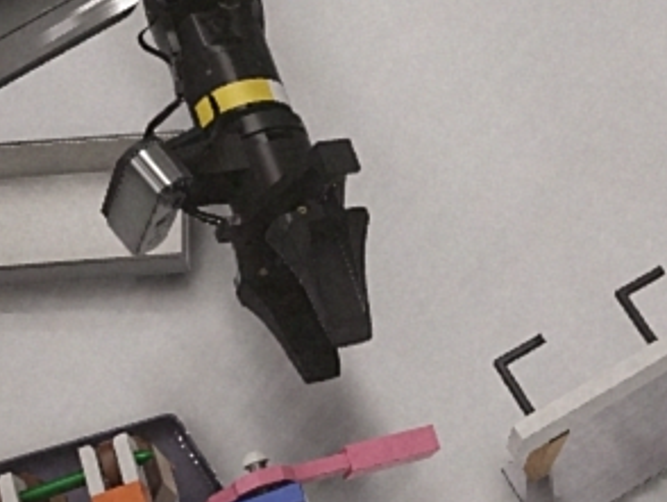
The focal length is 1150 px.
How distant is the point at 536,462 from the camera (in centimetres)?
72.3

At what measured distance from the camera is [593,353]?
0.81 m

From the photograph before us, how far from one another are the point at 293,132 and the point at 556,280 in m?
0.27

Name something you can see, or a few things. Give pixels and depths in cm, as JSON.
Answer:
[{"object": "pink angled bar", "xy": [407, 450], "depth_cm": 60.5}]

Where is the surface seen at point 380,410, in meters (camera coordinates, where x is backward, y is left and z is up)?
(-0.809, -0.033, -0.112)

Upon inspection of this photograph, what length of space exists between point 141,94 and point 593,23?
362 mm

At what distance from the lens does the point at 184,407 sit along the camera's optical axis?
82.0 cm

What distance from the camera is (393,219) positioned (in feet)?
2.83

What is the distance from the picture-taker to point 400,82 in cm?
90.8

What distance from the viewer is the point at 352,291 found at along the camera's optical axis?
24.38 inches

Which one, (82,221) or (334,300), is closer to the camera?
(334,300)

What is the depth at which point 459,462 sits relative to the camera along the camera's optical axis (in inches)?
31.12

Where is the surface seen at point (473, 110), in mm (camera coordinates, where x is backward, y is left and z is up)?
(-895, -109, 109)

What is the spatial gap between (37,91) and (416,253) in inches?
12.80

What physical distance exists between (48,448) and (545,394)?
342 millimetres

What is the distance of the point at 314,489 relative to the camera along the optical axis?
791 mm
